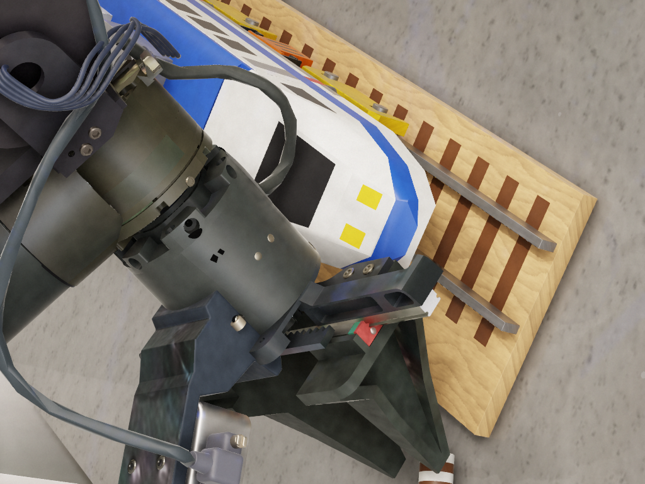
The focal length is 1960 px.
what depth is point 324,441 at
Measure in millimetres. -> 797 mm
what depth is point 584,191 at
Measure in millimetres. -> 770 mm
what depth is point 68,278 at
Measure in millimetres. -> 718 mm
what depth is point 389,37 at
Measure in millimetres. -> 899 mm
